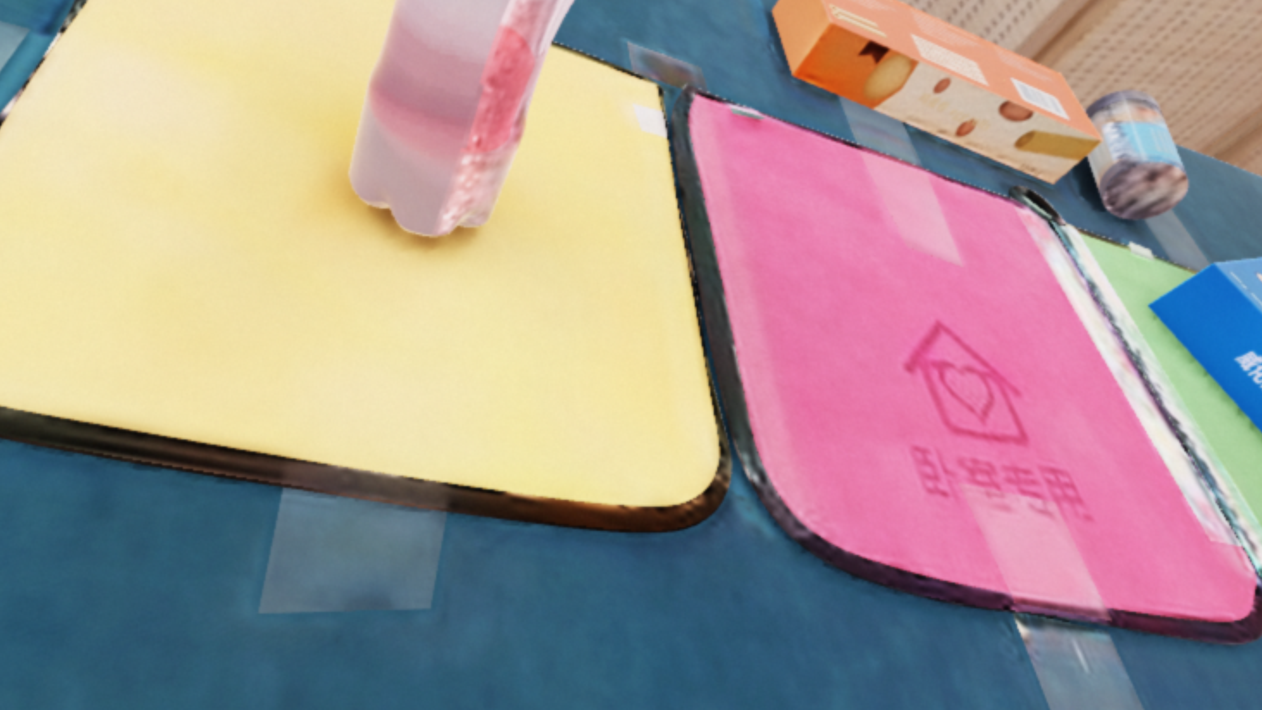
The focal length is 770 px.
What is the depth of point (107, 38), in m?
0.326
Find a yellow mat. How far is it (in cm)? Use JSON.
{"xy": [187, 216], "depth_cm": 28.6}
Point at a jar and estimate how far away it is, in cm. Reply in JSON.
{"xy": [1137, 164], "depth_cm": 55.4}
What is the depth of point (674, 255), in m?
0.372
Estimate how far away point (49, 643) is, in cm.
19.7
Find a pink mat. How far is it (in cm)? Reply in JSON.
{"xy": [1000, 397], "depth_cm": 39.5}
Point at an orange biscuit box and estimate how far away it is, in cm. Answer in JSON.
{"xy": [823, 49], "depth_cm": 51.9}
